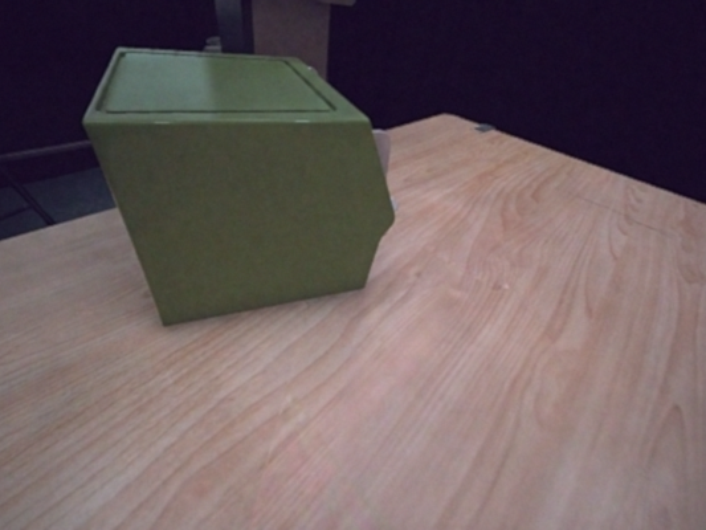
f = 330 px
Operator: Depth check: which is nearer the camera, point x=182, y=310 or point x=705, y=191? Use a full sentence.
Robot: Between point x=182, y=310 and point x=705, y=191, the lens is nearest to point x=182, y=310.
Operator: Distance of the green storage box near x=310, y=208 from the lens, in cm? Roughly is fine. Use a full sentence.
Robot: The green storage box near x=310, y=208 appears at a camera distance of 19 cm.
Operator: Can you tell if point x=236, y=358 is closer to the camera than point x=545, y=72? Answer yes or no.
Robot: Yes
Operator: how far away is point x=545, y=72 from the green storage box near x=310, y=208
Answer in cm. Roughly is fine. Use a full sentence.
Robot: The actual distance between the green storage box near x=310, y=208 and point x=545, y=72 is close to 158 cm.
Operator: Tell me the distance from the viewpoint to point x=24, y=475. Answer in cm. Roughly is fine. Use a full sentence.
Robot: Point x=24, y=475 has a depth from the camera of 15 cm.
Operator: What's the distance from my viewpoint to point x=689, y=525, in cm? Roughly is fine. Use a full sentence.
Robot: By my estimate, point x=689, y=525 is 16 cm from the camera.
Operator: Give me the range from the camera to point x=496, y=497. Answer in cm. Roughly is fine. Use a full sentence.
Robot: From the lens, point x=496, y=497 is about 16 cm away.
